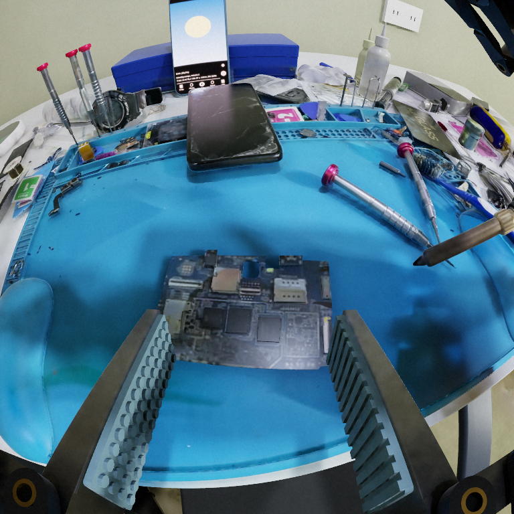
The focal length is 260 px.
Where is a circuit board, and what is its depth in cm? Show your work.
Position in the image: (272, 317)
Edge pixels: (157, 304), (332, 315)
Size in pixels = √((332 - 157)² + (315 - 304)²) = 175 px
Physical size ≈ 9.3 cm
Depth = focal length · physical size / size in pixels = 260 · 9.3 / 175 = 13.8 cm
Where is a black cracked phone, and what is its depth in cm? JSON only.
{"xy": [221, 122], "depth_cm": 20.4}
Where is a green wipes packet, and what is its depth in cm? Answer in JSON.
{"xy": [31, 187], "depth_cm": 18.5}
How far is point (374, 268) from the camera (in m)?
0.146
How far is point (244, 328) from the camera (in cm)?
12.3
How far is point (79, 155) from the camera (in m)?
0.218
